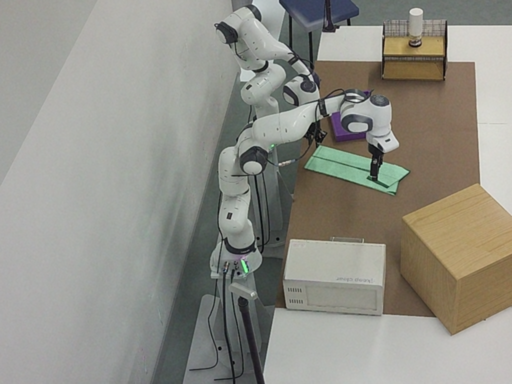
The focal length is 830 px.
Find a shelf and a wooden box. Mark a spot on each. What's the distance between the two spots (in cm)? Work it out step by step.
Shelf: at (415, 62), depth ≈ 419.1 cm
Wooden box: at (469, 252), depth ≈ 288.1 cm
Difference across the image ≈ 86.5 cm
Depth difference = 419.1 - 288.1 = 131.0 cm
Total distance = √(difference across the image² + depth difference²) = √(86.5² + 131.0²) = 157.0 cm
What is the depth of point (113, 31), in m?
3.22
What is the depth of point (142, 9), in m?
3.54
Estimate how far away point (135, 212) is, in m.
3.55
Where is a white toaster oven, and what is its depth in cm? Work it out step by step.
Position in the image: (308, 273)
Edge pixels: (284, 270), (384, 277)
Apparent span = √((384 - 284)² + (277 - 270)²) = 100 px
Physical span ≈ 37.0 cm
Depth = focal length · physical span / apparent span = 830 · 37.0 / 100 = 307.1 cm
